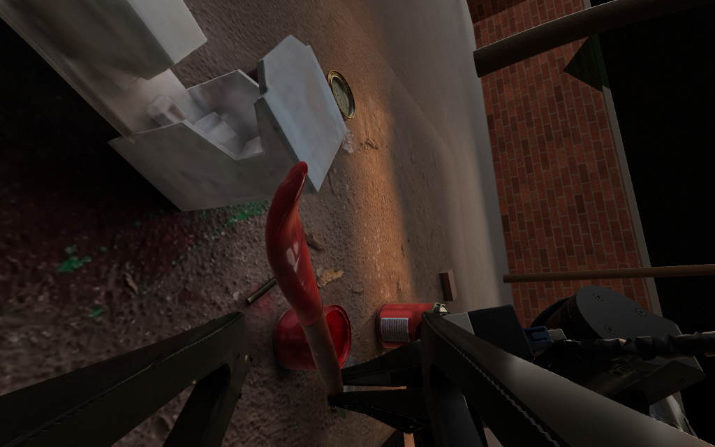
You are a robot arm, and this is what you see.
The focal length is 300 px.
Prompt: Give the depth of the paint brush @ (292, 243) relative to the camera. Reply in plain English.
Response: The depth of the paint brush @ (292, 243) is 9 cm.

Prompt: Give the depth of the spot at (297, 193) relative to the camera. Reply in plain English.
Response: The depth of the spot at (297, 193) is 7 cm.

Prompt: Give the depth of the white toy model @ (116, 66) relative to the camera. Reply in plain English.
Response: The depth of the white toy model @ (116, 66) is 22 cm.

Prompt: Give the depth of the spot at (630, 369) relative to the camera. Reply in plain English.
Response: The depth of the spot at (630, 369) is 18 cm.

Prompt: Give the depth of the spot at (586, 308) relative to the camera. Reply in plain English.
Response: The depth of the spot at (586, 308) is 20 cm.

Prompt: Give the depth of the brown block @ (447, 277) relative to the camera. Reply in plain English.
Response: The depth of the brown block @ (447, 277) is 104 cm.

